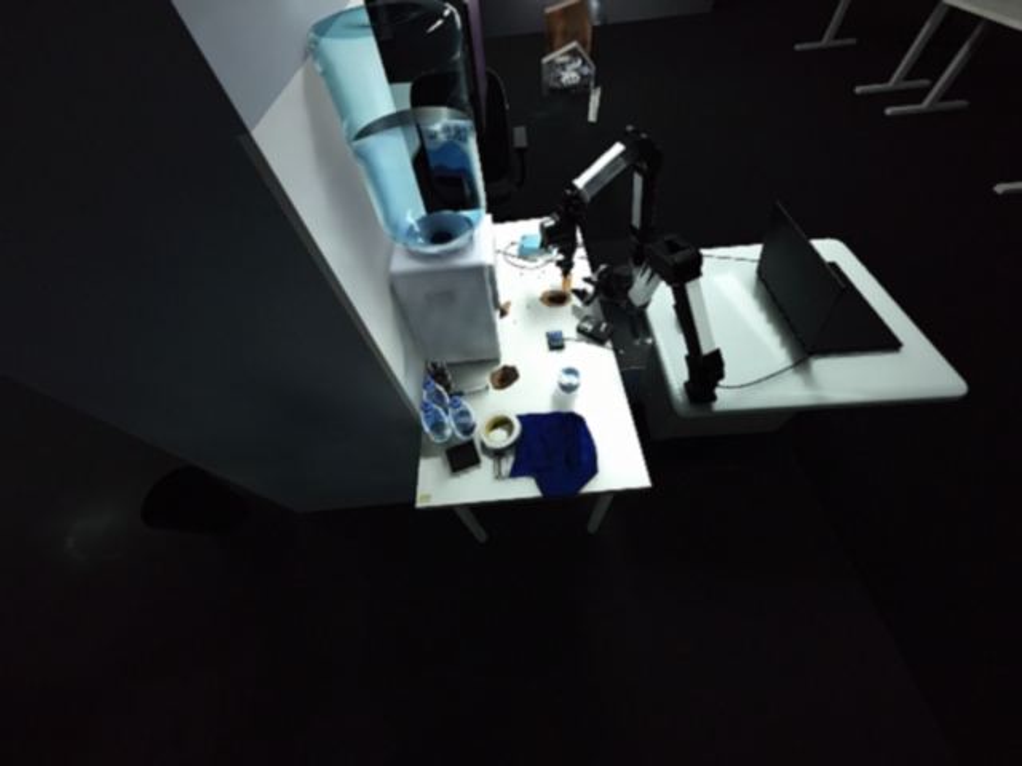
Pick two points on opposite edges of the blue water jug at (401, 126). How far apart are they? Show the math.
Actual span: about 24.9 cm
Opposite edges: (343, 136), (474, 114)
Apparent span = sqrt((474 - 343)^2 + (136 - 114)^2) = 133 px
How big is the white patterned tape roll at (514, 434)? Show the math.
Actual span: about 11.1 cm
Opposite edges: (481, 430), (520, 430)
Apparent span = 520 - 481 = 39 px
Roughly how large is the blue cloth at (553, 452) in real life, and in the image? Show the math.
Actual span: about 23.9 cm
Opposite edges: (553, 411), (553, 497)
Apparent span = 497 - 411 = 86 px
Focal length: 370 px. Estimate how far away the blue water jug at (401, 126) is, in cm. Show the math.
Distance from the camera = focal length * actual span / apparent span = 370 * 24.9 / 133 = 69.3 cm
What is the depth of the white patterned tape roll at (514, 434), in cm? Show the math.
Distance from the camera = focal length * actual span / apparent span = 370 * 11.1 / 39 = 105.3 cm
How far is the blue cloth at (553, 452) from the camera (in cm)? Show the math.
Distance from the camera = focal length * actual span / apparent span = 370 * 23.9 / 86 = 102.8 cm
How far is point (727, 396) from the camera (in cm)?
102.7
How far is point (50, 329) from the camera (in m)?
0.69
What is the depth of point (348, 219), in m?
0.72
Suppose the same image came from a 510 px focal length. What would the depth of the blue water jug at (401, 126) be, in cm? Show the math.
Distance from the camera = focal length * actual span / apparent span = 510 * 24.9 / 133 = 95.5 cm
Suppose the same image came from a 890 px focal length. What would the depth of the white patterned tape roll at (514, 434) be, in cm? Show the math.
Distance from the camera = focal length * actual span / apparent span = 890 * 11.1 / 39 = 253.3 cm
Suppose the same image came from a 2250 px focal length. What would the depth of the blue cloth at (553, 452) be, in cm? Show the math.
Distance from the camera = focal length * actual span / apparent span = 2250 * 23.9 / 86 = 625.3 cm
